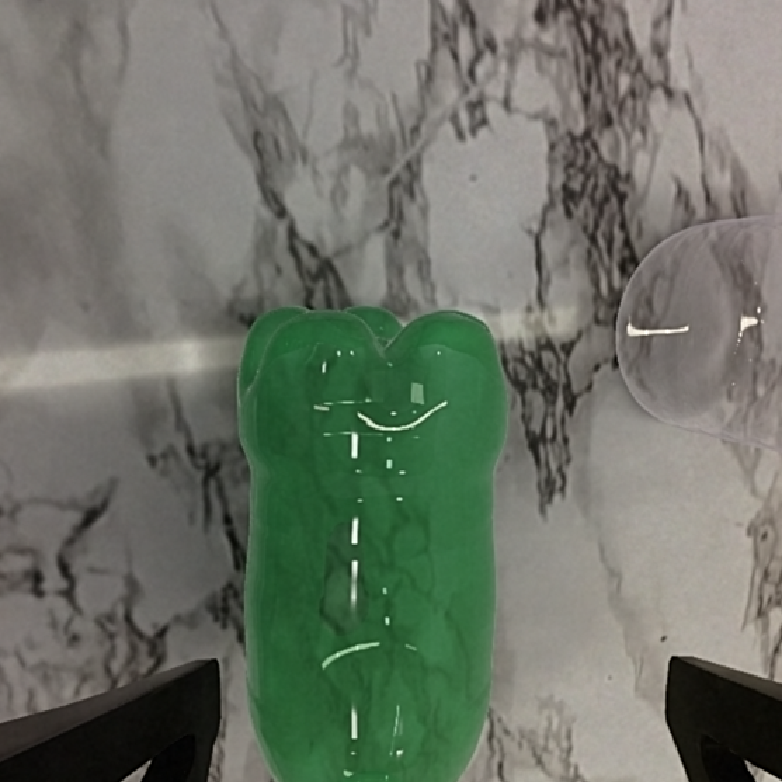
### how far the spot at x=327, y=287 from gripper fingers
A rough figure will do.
About 10 centimeters.

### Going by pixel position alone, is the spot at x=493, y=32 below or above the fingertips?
Above.

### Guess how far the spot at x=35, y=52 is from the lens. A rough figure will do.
About 13 centimeters.

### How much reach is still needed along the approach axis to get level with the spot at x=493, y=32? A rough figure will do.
About 7 centimeters.

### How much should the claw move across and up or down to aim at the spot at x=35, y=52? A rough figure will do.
Left by 9 centimeters, up by 13 centimeters.

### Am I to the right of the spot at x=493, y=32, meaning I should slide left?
No.

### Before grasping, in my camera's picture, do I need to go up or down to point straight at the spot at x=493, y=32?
Up.

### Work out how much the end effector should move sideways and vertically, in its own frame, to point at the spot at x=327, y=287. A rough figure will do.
Left by 3 centimeters, up by 8 centimeters.

